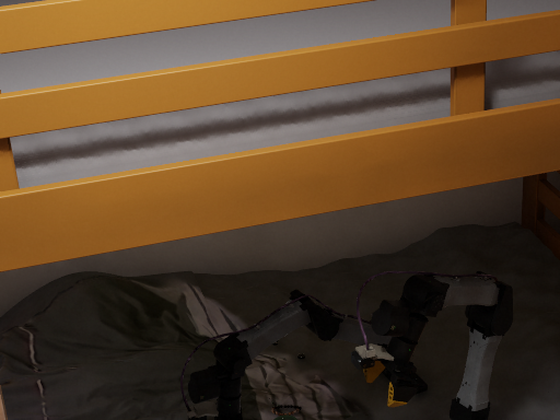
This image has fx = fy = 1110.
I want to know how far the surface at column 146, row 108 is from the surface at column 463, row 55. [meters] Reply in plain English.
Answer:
The surface at column 146, row 108 and the surface at column 463, row 55 are 0.56m apart.
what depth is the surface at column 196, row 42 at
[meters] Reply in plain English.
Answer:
The camera is separated from the surface at column 196, row 42 by 2.38m.
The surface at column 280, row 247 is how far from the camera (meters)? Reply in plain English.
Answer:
Along the camera's viewing axis, the surface at column 280, row 247 is 3.53m out.
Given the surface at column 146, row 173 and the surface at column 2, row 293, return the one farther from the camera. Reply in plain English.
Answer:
Between the surface at column 146, row 173 and the surface at column 2, row 293, the one lying at greater depth is the surface at column 2, row 293.
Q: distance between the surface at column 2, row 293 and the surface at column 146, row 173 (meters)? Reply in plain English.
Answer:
From the surface at column 2, row 293 to the surface at column 146, row 173 it is 1.62m.
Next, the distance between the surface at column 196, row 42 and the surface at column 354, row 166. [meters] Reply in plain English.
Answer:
The estimated distance from the surface at column 354, row 166 to the surface at column 196, row 42 is 0.58m.
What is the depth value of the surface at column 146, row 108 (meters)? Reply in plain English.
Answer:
From the viewpoint of this photo, the surface at column 146, row 108 is 1.83m away.
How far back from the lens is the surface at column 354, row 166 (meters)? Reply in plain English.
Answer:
From the lens, the surface at column 354, row 166 is about 1.98m away.
